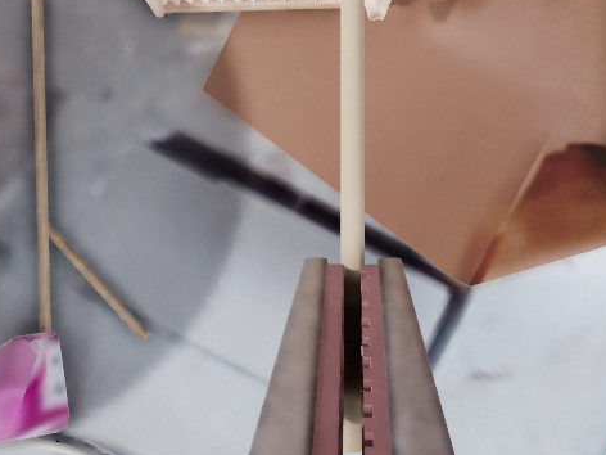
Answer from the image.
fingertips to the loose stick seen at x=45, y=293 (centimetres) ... 20.1
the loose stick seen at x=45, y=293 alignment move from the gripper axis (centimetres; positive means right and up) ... -14.3, -8.5
